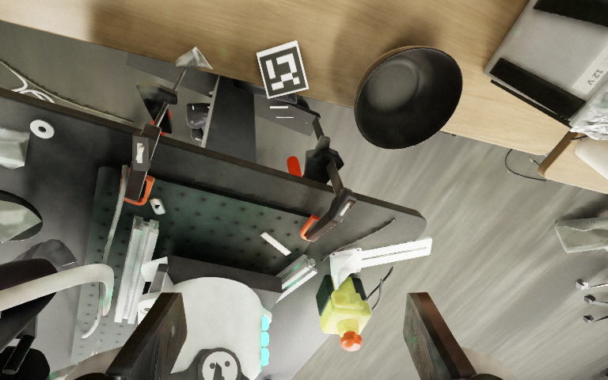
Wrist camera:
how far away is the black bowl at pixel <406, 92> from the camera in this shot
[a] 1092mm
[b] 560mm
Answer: [b] 560mm
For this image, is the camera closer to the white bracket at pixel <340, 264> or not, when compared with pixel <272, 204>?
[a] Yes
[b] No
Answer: [b] No
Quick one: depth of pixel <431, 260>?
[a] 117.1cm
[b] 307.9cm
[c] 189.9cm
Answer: [c] 189.9cm
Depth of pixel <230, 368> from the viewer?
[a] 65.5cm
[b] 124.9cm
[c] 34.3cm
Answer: [c] 34.3cm
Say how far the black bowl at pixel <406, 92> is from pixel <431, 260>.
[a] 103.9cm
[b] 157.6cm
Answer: [b] 157.6cm
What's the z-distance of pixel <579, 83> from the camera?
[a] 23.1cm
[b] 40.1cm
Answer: [b] 40.1cm
